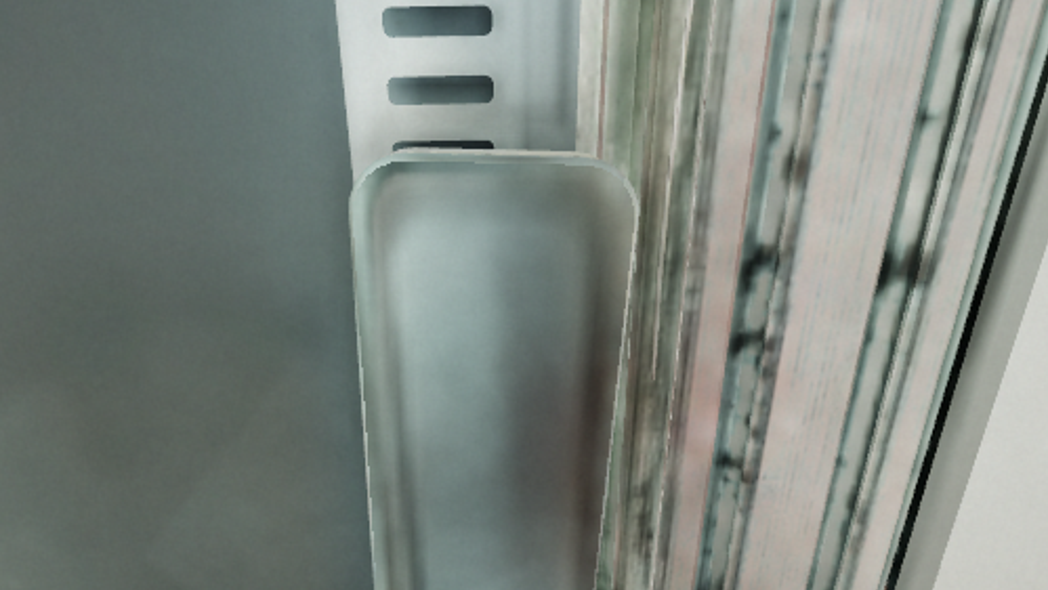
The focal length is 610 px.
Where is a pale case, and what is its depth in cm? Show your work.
Location: (463, 502)
Edges: (365, 457), (608, 463)
Span in pixels = sqrt((608 - 365)^2 + (463 - 457)^2) = 243 px
True span ≈ 4.7 cm
Distance from the camera = focal length * true span / span in pixels = 610 * 4.7 / 243 = 11.8 cm
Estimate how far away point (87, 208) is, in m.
0.125
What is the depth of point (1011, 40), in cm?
11.2
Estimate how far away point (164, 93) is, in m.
0.117
